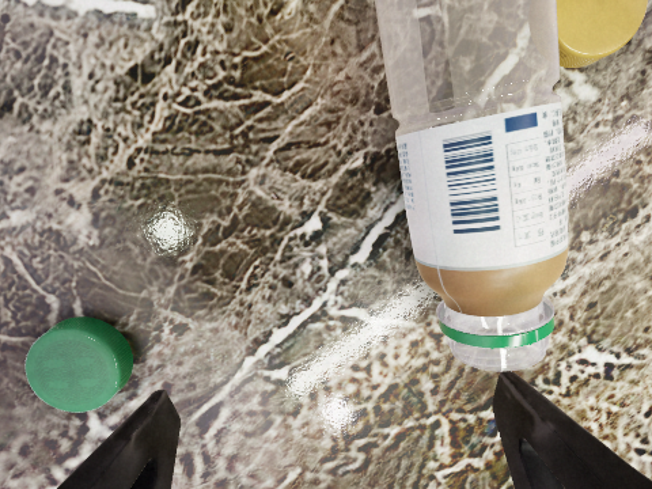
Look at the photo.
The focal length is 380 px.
Input: Camera distance of the coffee bottle located at <466, 175>, in mm?
Output: 115 millimetres, roughly.
Input: Please give distance of the coffee bottle located at <466, 175> from the green bottle cap located at <91, 356>. Give it in mm.
Output: I'd say 161 millimetres.
Input: What depth would a depth sensor at the camera report for the green bottle cap located at <91, 356>, in mm?
Output: That's 157 millimetres.
Input: Tell me: the surface at <78, 428> or the surface at <129, 432>, which is nearer the camera?
Output: The surface at <129, 432> is closer to the camera.
